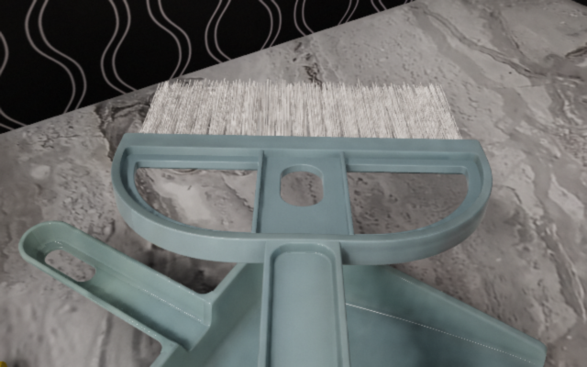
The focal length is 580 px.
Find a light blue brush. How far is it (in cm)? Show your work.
Pixel: (305, 264)
Opposite edges: (126, 222), (480, 222)
Span in pixels = 480 - 126 = 354 px
Physical span ~ 8.8 cm
Distance = focal length * physical span / span in pixels = 580 * 8.8 / 354 = 14.4 cm
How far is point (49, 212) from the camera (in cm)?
27.8
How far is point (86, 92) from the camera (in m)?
0.421
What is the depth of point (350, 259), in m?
0.139
